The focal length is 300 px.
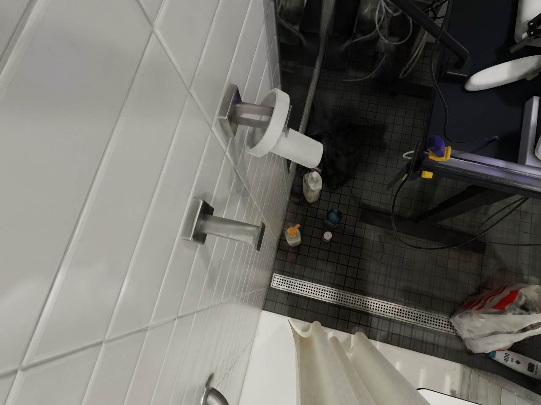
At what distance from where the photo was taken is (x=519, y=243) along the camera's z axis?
1458mm

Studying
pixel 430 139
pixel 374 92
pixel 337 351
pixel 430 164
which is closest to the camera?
pixel 430 139

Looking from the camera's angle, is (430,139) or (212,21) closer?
(212,21)

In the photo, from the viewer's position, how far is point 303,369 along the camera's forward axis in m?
0.925

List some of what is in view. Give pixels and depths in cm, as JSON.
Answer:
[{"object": "dark jacket", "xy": [338, 134], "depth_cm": 158.7}, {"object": "orange-topped pump bottle", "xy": [295, 239], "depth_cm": 134.5}, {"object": "cream bottle", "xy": [312, 195], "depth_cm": 146.0}, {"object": "elongated white bar", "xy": [500, 78], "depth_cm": 67.7}]

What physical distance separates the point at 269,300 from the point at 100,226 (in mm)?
1385

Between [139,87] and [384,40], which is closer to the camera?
[139,87]

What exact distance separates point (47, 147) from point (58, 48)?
0.049 meters

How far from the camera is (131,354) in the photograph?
0.288 metres

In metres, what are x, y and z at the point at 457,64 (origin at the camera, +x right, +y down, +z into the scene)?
(0.425, -0.314, 0.687)

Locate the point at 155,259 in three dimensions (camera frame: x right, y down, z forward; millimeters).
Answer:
(-112, 56, 295)

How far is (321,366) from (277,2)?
0.852 metres

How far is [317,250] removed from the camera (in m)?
1.541

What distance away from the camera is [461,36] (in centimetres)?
75.1

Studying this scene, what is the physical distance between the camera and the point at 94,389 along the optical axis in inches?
9.50

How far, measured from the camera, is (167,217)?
0.300 metres

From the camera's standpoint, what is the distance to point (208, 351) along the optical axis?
58.7 centimetres

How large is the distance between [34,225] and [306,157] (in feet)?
1.146
